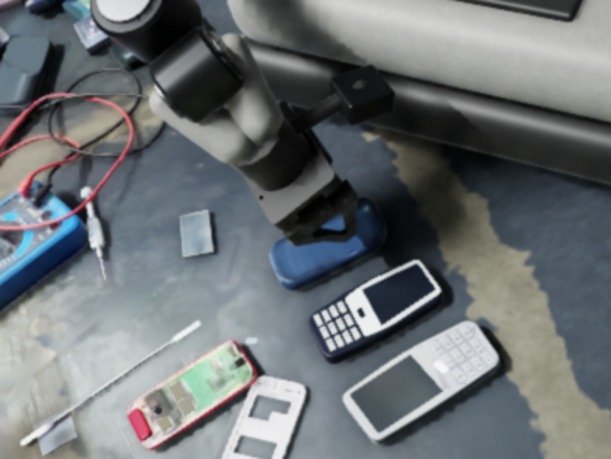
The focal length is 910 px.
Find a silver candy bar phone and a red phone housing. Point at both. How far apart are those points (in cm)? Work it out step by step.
Silver candy bar phone: pixel (462, 346), depth ~ 76.5 cm
Red phone housing: pixel (226, 371), depth ~ 78.7 cm
Gap in the image plane ~ 20.6 cm
Depth gap = 78.7 - 76.5 = 2.2 cm
Straight-line distance = sqrt(gap in the image plane**2 + depth gap**2) = sqrt(20.6**2 + 2.2**2) = 20.7 cm
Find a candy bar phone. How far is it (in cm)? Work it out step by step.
Position in the image: (367, 316)
Edge pixels: (315, 340), (436, 279)
Size in pixels = sqrt((436 - 315)**2 + (340 - 279)**2) = 136 px
Real size ~ 12.0 cm
Distance = focal length * real size / size in pixels = 910 * 12.0 / 136 = 80.3 cm
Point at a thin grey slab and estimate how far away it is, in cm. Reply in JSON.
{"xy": [192, 240], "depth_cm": 88.2}
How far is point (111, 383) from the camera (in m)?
0.802
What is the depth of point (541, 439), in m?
0.725
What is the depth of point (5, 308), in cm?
86.9
